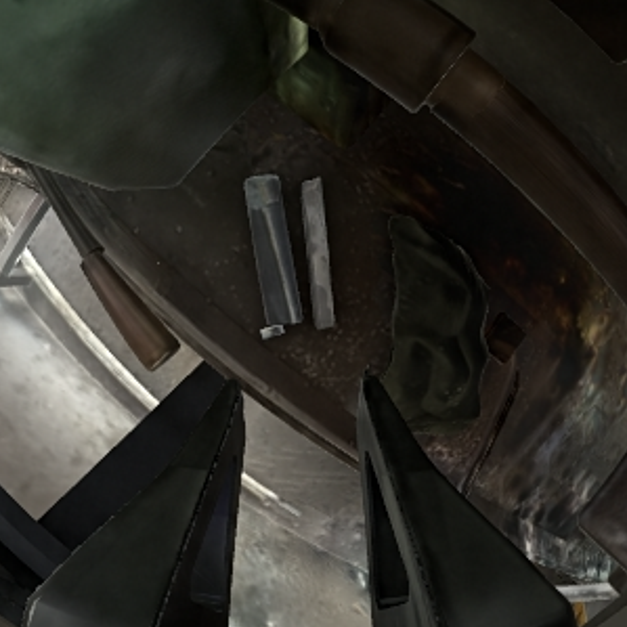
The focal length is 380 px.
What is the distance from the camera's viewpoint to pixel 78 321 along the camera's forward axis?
1.00 m

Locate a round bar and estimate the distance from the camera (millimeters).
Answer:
(271, 204), 216 millimeters

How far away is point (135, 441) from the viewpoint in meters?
0.25

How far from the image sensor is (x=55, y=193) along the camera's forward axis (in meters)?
0.12

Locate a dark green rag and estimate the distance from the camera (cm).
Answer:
[430, 277], 21.7 cm

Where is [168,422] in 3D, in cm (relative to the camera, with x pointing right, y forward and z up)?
(-12.3, 30.7, -9.8)

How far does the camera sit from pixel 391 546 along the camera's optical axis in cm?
8.3

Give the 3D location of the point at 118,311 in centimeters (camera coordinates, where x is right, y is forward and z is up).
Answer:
(-6.8, 12.2, -0.2)

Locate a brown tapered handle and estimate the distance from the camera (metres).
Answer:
[133, 326], 0.122 metres

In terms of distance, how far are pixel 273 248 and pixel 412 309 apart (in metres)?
0.09

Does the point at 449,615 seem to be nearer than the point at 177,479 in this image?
Yes

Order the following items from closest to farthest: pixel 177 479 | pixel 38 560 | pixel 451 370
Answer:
pixel 177 479 < pixel 38 560 < pixel 451 370

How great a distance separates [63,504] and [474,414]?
24.4 cm

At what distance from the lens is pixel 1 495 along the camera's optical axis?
0.373ft

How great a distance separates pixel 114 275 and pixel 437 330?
167 millimetres

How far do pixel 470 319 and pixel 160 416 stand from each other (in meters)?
0.26

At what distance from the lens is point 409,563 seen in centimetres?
5.2

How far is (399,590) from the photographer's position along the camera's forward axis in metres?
0.08

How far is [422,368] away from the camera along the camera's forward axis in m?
0.21

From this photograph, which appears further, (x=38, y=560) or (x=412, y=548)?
(x=38, y=560)
